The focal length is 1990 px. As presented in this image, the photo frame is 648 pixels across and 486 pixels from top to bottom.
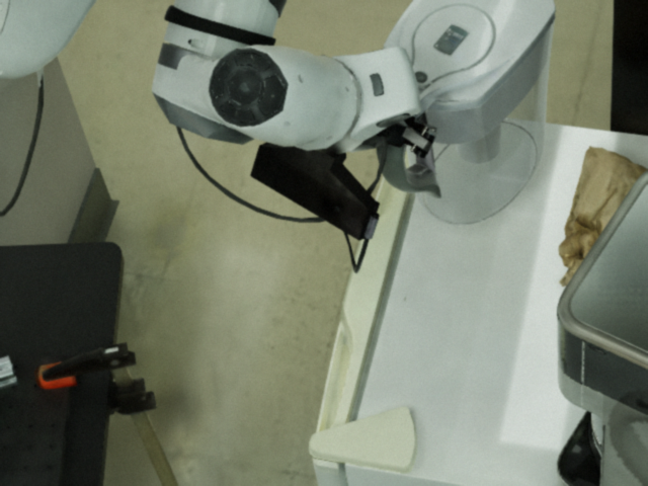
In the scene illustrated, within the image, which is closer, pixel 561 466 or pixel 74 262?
pixel 561 466

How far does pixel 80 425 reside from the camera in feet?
7.20

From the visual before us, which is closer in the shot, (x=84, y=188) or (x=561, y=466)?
(x=561, y=466)

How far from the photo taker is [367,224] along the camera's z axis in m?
1.87

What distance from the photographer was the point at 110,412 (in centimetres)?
227.8

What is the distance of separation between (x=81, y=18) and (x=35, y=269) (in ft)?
2.24

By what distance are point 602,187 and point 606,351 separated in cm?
47.5

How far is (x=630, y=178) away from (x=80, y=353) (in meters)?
0.65

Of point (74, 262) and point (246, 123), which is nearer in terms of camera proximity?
point (246, 123)

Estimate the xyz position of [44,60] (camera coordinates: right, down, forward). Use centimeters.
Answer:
(-23.5, -15.4, 167.0)

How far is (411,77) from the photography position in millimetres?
1833

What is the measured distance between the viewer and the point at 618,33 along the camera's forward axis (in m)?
2.19

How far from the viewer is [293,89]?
68.09 inches

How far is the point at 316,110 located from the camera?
1760 millimetres

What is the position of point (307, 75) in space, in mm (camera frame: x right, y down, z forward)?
(-15, -147, 1747)

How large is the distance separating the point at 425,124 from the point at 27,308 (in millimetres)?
547

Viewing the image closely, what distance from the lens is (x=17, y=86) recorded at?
116.37 inches
